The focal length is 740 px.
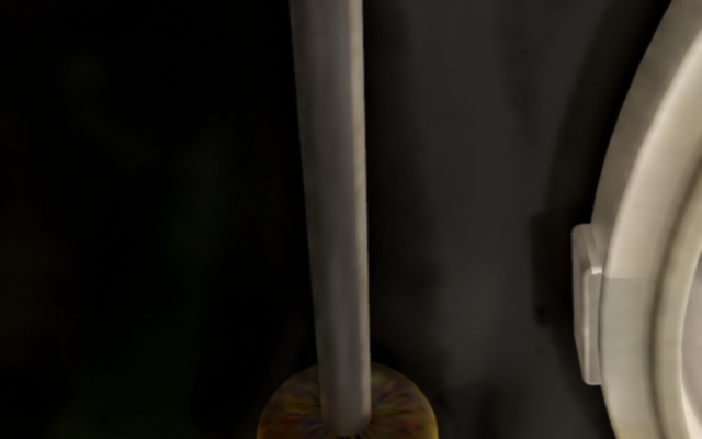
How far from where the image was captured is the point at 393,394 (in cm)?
7.3

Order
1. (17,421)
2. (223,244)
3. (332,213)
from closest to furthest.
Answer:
(332,213) < (223,244) < (17,421)

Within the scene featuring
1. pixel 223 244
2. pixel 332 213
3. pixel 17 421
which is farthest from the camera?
pixel 17 421

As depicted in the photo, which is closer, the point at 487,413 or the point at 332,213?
the point at 332,213

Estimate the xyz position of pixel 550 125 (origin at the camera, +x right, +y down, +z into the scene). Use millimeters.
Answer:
(17, -8, 64)

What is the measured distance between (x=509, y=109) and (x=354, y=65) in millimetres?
20

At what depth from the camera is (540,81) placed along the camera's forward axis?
0.061 m

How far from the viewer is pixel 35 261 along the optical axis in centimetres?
7.9

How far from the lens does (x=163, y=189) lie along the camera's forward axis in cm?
7.2

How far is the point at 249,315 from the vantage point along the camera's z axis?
0.080m

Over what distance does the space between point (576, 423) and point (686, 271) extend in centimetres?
3.4

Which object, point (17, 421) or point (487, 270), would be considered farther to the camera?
point (17, 421)

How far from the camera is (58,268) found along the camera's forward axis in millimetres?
79

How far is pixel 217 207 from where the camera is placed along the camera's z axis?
0.072 meters

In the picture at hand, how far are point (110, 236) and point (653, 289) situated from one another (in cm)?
5.2

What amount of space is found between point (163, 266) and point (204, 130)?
0.058ft

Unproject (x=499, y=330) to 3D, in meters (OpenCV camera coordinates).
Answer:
(0.016, 0.012, 0.078)

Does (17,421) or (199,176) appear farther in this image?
(17,421)

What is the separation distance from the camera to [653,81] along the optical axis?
0.053m

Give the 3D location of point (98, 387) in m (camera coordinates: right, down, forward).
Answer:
(-0.031, 0.021, 0.090)

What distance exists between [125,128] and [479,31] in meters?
0.033

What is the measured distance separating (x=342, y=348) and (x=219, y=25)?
29 millimetres

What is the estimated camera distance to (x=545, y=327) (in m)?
0.077
